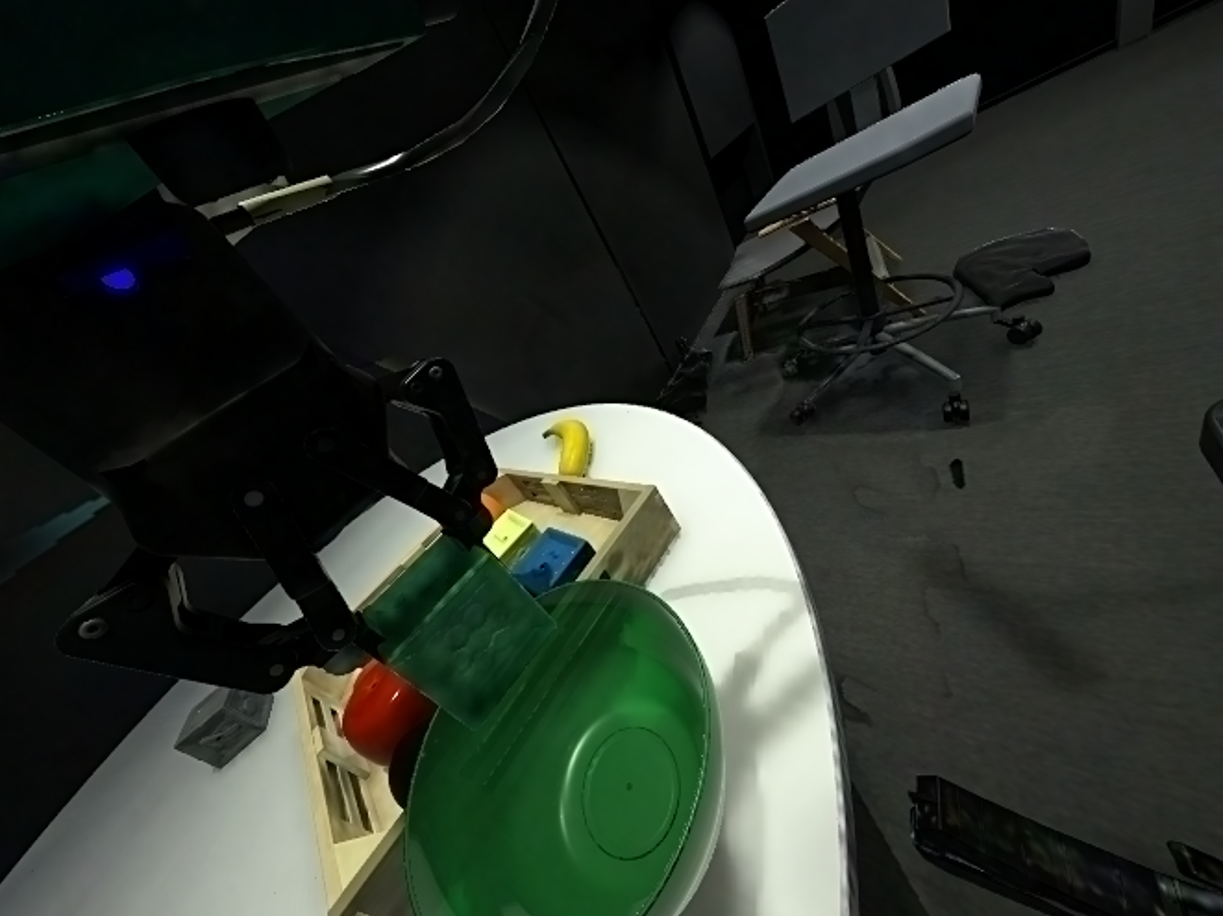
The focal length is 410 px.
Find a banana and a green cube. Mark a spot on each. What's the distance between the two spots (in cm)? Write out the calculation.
Banana: at (578, 437), depth ≈ 53.1 cm
Green cube: at (481, 643), depth ≈ 17.2 cm
Difference in the image plane ≈ 11.1 cm
Depth difference = 53.1 - 17.2 = 35.9 cm
Distance = √(difference in the image plane² + depth difference²) = √(11.1² + 35.9²) = 37.6 cm
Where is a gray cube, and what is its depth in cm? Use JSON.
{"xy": [208, 742], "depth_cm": 42.6}
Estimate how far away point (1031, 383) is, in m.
1.143
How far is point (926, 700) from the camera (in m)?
0.754
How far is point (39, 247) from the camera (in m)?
0.087
